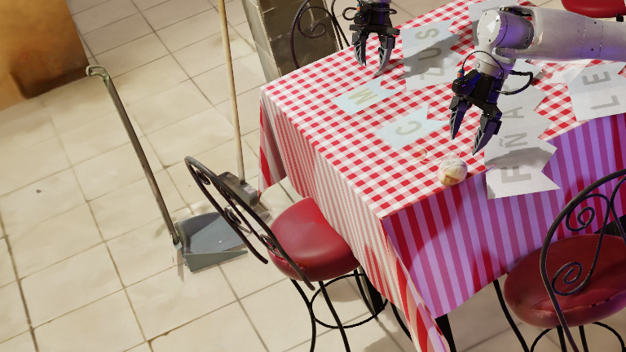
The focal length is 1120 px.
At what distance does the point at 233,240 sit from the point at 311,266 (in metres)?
1.099

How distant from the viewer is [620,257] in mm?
2521

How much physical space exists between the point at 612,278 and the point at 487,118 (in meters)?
0.469

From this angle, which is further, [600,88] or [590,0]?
[590,0]

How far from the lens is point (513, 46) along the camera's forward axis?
7.685 feet

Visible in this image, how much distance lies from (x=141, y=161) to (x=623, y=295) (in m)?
1.767

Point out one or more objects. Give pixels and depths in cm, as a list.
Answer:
- grey long-handled dustpan (194, 233): 399.7 cm
- broom (238, 188): 404.0 cm
- black iron chair (304, 223): 293.4 cm
- grey pennant (442, 76): 285.5 cm

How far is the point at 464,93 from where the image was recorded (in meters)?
2.357

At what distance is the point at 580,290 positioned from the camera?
2455 mm

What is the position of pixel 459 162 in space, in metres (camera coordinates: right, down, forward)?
(0.318, -0.029, 2.437)

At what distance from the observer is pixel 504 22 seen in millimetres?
2307

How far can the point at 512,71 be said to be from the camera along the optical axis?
2.405 metres

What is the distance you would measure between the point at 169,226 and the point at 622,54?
1.932 m

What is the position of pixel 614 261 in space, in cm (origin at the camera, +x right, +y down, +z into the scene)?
(67.7, 19.3, 251.1)

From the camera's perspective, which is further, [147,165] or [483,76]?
[147,165]

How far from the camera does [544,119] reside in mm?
2569

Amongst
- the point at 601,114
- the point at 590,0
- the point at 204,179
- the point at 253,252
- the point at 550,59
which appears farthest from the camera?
the point at 590,0

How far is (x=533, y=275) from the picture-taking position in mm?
2539
